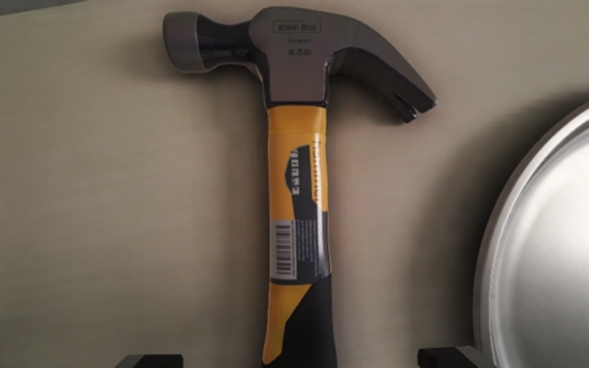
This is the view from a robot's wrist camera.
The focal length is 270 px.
The gap between the jaw tips and pixel (14, 99) is about 17 centimetres.
The gap between the jaw tips and pixel (576, 336) is about 14 centimetres.
The gap between the jaw tips and pixel (392, 243) is about 7 centimetres.
